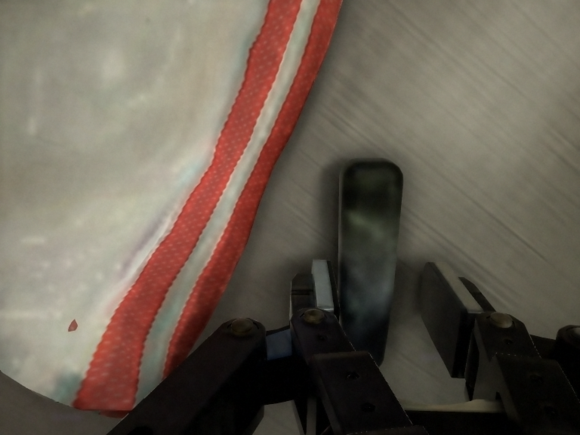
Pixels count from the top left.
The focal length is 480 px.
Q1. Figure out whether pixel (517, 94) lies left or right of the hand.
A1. Right

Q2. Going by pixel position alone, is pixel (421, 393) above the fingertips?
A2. Nope

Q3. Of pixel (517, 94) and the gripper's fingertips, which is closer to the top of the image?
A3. Pixel (517, 94)

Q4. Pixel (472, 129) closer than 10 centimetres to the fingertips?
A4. Yep

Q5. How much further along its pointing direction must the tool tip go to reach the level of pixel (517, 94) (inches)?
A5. 0.3 inches

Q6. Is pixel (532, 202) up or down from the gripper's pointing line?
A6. Up

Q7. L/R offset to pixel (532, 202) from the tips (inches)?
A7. 2.1 inches right

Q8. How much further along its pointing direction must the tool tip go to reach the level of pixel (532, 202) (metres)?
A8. 0.006 metres

